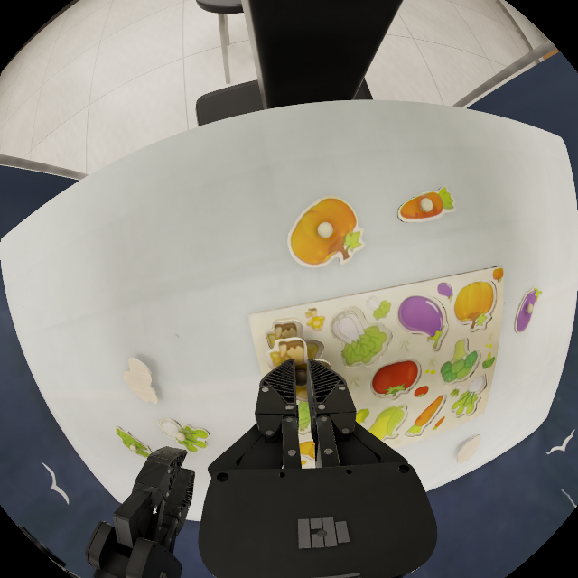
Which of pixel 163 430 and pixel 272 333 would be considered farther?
pixel 163 430

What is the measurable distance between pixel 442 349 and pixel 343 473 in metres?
0.22

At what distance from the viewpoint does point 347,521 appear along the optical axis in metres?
0.05

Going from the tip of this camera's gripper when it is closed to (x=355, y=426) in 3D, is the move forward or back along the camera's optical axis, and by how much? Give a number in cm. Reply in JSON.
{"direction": "back", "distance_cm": 7.8}

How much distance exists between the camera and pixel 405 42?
729 millimetres

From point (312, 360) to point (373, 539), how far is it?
0.15m

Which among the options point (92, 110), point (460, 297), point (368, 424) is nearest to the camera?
point (460, 297)

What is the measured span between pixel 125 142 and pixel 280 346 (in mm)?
1238

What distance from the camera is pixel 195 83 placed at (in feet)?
2.61

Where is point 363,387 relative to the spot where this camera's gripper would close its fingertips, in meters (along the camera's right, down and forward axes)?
(0.069, 0.035, 0.042)

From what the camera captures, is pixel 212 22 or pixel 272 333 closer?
pixel 272 333

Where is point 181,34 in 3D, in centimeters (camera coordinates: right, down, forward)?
(-55.9, -132.8, 71.7)

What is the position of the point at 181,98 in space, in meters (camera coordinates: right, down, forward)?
(-0.483, -0.851, 0.811)

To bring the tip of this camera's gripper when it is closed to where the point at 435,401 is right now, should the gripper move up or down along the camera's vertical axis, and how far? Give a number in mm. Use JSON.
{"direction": "down", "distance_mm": 71}

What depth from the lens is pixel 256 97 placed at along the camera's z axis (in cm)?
59.7

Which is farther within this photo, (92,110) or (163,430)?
(92,110)

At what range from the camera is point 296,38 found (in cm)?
16.2

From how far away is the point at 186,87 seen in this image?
79.8cm

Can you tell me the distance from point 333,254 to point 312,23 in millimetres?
238

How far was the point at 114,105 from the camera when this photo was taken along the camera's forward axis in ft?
2.60

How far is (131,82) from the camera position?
77.0 centimetres

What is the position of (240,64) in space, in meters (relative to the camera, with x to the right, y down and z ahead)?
(-0.217, -1.009, 0.781)

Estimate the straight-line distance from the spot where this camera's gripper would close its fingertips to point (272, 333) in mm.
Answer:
49

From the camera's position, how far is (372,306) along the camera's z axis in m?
0.22

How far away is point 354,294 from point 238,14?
153.9cm

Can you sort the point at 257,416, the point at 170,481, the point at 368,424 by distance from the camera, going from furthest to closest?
the point at 368,424
the point at 170,481
the point at 257,416

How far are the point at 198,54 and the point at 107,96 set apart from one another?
539mm
